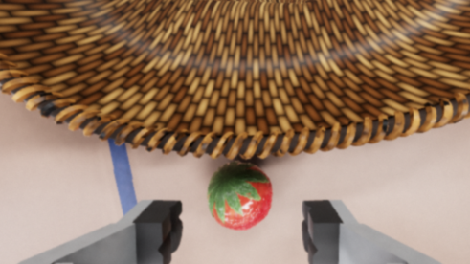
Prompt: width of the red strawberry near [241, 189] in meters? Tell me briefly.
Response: Just about 0.030 meters.

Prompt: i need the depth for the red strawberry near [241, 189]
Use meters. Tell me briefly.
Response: 0.092 meters.

